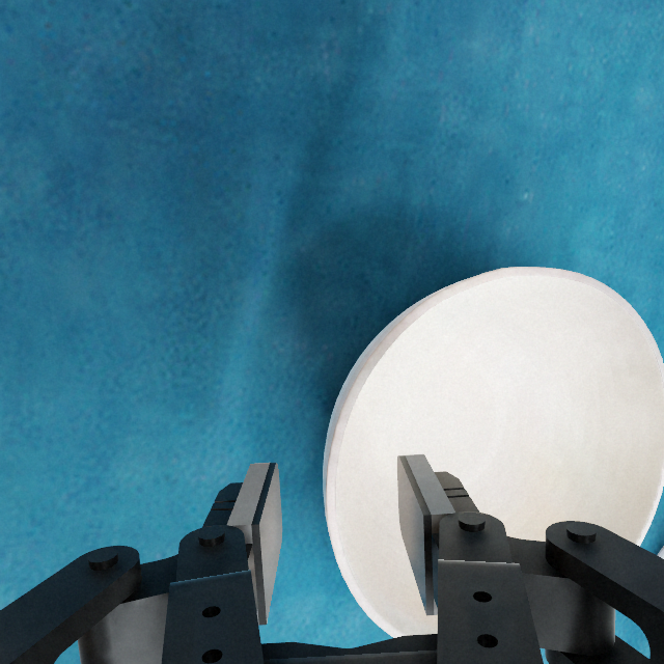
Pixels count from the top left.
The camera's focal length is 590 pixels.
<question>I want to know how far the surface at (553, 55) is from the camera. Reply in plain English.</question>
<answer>22 cm from the camera.</answer>
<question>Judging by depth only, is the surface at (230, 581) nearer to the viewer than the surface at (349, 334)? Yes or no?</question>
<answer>Yes</answer>
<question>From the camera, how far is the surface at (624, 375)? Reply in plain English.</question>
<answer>Around 20 cm.</answer>
